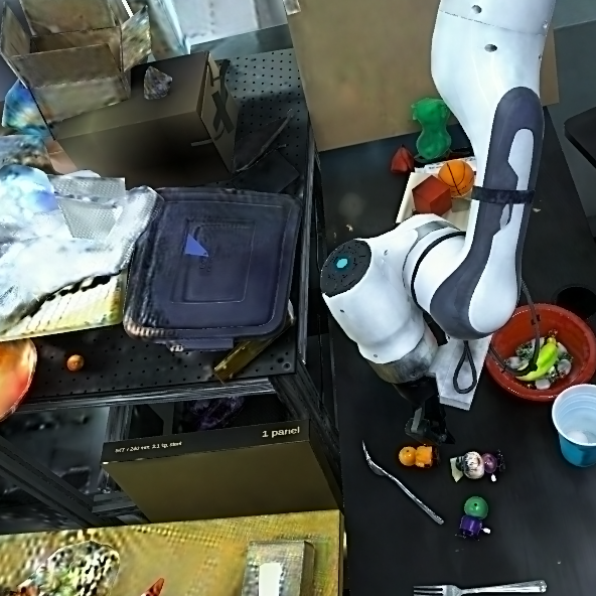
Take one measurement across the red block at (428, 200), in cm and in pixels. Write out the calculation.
True size ~ 7.1 cm
Edge pixels: (416, 210), (448, 186)
Apparent size = sqrt((448 - 416)**2 + (210 - 186)**2) = 40 px
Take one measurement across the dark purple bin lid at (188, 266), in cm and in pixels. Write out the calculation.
True size ~ 28.2 cm
Edge pixels: (131, 258), (291, 282)
Apparent size = sqrt((291 - 131)**2 + (282 - 258)**2) = 162 px
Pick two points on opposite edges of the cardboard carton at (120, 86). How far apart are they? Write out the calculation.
True size ~ 34.7 cm
Edge pixels: (31, 93), (224, 80)
Apparent size = sqrt((224 - 31)**2 + (93 - 80)**2) = 193 px
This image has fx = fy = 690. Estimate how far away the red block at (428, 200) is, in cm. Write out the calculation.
Depth = focal length * true size / apparent size = 690 * 7.1 / 40 = 122.5 cm
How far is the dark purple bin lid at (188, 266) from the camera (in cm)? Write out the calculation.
Depth = focal length * true size / apparent size = 690 * 28.2 / 162 = 120.1 cm
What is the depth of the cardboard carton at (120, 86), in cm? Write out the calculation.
Depth = focal length * true size / apparent size = 690 * 34.7 / 193 = 124.1 cm
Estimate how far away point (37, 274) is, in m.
1.16
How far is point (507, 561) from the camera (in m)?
0.99
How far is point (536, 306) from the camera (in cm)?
115.1
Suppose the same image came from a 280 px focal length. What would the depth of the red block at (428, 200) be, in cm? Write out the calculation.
Depth = focal length * true size / apparent size = 280 * 7.1 / 40 = 49.7 cm
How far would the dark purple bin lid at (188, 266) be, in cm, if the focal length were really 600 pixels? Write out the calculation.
Depth = focal length * true size / apparent size = 600 * 28.2 / 162 = 104.4 cm
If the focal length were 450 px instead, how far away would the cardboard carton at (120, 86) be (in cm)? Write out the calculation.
Depth = focal length * true size / apparent size = 450 * 34.7 / 193 = 80.9 cm
